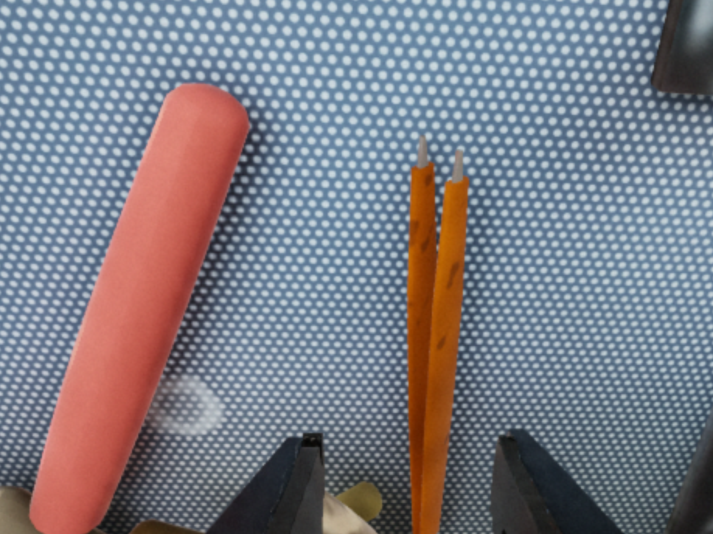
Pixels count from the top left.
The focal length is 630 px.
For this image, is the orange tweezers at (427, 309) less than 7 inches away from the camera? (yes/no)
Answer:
Yes.
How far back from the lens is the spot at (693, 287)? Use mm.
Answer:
110 millimeters.
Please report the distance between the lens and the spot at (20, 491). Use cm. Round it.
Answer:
14 centimeters.
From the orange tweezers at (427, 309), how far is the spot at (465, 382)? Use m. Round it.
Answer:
0.02 meters.
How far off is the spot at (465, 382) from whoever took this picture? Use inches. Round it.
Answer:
5 inches.
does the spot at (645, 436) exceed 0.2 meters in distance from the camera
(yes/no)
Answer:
No.
